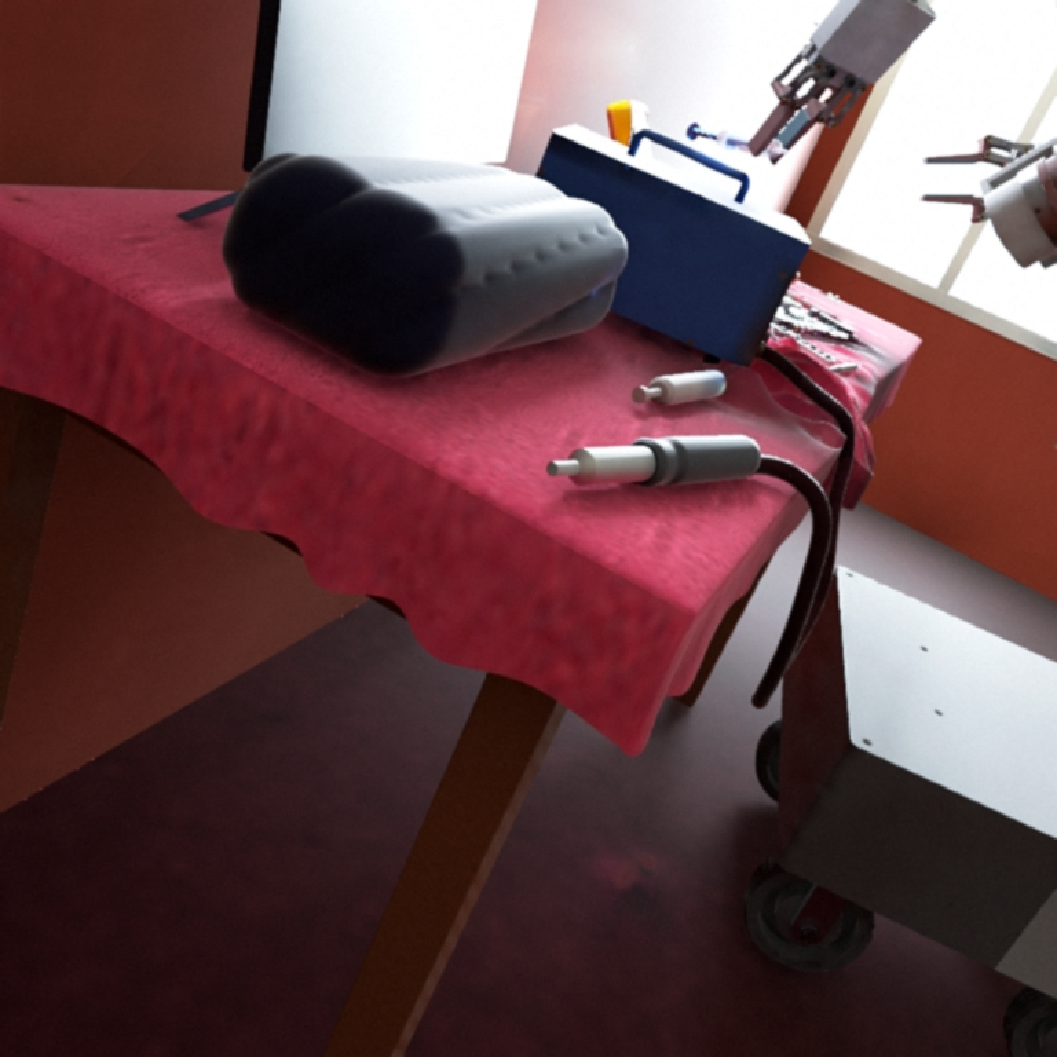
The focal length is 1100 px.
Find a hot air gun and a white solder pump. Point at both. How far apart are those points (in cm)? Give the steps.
Hot air gun: at (681, 464), depth ≈ 66.6 cm
White solder pump: at (697, 387), depth ≈ 86.3 cm
Offset across the image ≈ 8.2 cm
Depth offset = 86.3 - 66.6 = 19.7 cm
Distance = sqrt(offset across the image^2 + depth offset^2) = sqrt(8.2^2 + 19.7^2) = 21.3 cm
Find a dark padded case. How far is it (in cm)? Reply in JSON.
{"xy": [428, 255], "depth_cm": 61.2}
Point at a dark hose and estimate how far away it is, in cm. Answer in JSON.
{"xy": [808, 593], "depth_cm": 80.5}
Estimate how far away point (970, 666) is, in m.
1.591
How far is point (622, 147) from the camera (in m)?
1.087
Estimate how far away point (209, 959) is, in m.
1.165
